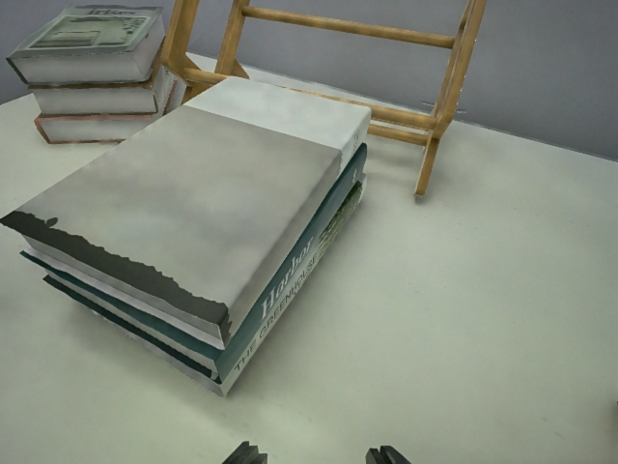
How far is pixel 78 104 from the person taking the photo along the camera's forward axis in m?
0.44

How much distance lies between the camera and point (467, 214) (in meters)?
0.41

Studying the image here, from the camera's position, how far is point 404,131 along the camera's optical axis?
1.472 feet

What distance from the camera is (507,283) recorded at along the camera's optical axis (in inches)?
13.23

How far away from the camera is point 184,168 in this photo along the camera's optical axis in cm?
26.1

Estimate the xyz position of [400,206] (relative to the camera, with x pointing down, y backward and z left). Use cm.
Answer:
(-3.2, -41.1, -11.3)

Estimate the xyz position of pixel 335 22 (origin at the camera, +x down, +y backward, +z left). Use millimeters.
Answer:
(-312, -497, -40)

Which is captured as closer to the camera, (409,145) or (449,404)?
(449,404)

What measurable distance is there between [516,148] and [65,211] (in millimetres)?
584

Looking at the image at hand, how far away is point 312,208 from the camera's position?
26.3cm

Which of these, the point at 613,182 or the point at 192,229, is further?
the point at 613,182

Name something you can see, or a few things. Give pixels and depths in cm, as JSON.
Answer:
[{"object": "brown book", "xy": [152, 94], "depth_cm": 44.4}, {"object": "wooden rack", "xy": [444, 108], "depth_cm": 34.3}, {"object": "grey book", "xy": [115, 28], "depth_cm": 47.4}, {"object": "teal book", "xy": [205, 361], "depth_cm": 21.7}]

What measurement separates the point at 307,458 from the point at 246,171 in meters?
0.21

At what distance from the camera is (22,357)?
0.858 ft

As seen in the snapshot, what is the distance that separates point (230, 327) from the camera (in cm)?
18.9

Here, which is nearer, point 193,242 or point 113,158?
point 193,242

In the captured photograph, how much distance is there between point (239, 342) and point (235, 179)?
4.69 inches

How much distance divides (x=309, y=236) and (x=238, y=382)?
12.7cm
